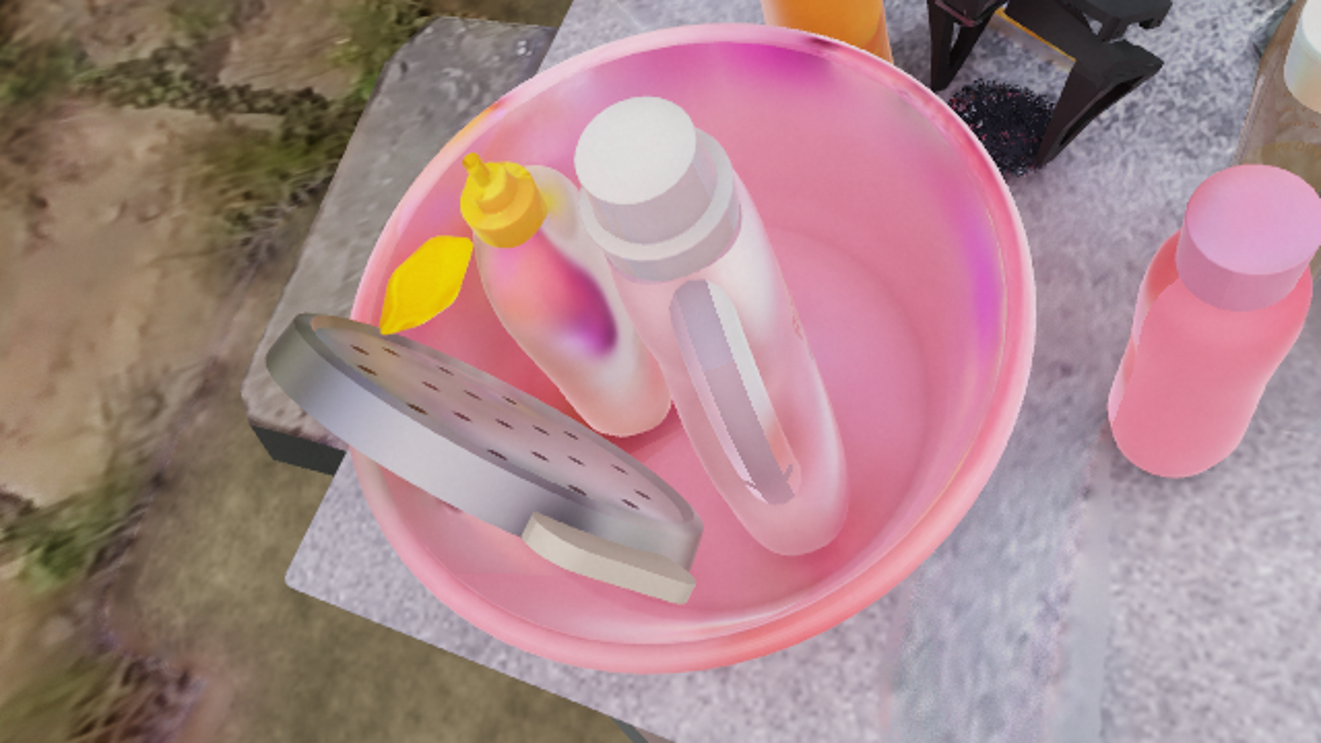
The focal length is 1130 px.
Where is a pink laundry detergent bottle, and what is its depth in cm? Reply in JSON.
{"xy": [733, 343], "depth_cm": 43.5}
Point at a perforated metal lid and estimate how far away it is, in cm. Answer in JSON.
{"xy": [492, 424], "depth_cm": 45.7}
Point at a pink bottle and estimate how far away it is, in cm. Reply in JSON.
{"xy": [1206, 413], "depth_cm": 50.0}
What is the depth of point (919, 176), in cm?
58.6
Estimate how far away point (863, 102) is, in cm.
58.9
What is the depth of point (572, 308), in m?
0.53
